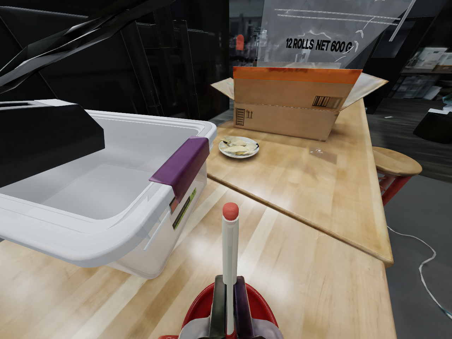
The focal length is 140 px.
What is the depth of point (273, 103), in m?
0.545
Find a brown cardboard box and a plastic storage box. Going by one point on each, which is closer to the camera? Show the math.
Brown cardboard box: at (262, 83), depth ≈ 50.5 cm
Plastic storage box: at (146, 256), depth ≈ 17.7 cm
Comparison: 17.7 < 50.5
Answer: plastic storage box
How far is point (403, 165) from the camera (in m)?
0.939
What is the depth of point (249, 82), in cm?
51.6
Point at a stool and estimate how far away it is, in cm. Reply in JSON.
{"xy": [383, 160], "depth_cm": 98.6}
